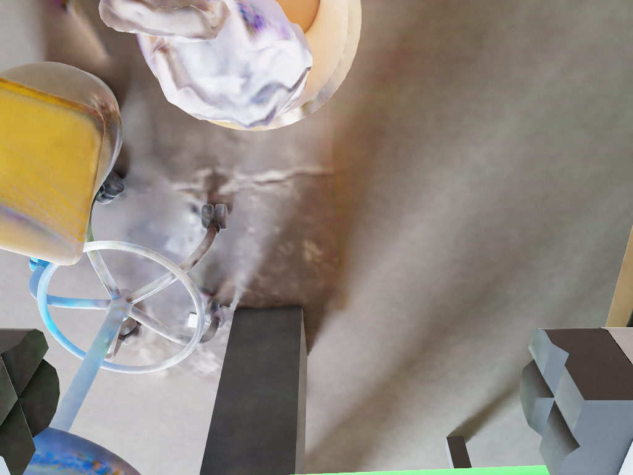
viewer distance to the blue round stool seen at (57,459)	50.2 centimetres
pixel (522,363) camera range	119.4 centimetres
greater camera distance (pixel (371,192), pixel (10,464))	pixel (371,192)
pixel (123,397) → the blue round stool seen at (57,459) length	79.3 centimetres
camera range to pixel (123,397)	125.1 centimetres
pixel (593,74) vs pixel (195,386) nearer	pixel (593,74)
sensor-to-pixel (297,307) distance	111.3 centimetres
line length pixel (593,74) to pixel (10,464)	98.4 centimetres
